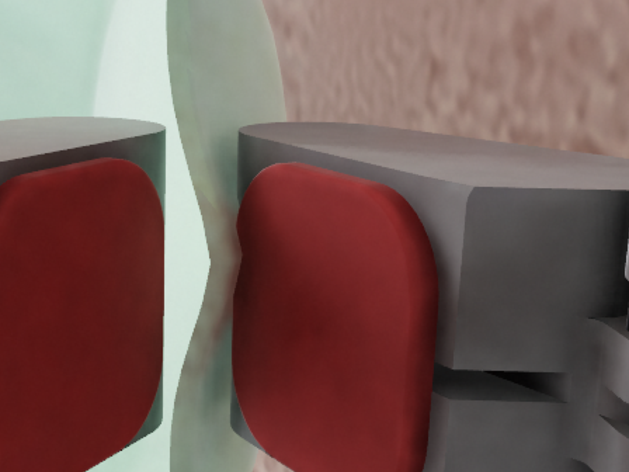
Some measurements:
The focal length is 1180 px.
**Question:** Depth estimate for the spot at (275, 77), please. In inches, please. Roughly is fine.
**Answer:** 6 in

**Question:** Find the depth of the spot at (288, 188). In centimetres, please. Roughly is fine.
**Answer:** 12 cm

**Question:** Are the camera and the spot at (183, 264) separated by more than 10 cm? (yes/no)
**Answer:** yes

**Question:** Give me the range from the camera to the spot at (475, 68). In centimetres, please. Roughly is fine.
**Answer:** 24 cm

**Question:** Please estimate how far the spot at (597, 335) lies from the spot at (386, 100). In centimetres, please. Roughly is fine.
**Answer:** 16 cm

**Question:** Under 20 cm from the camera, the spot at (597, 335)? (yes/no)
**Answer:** yes

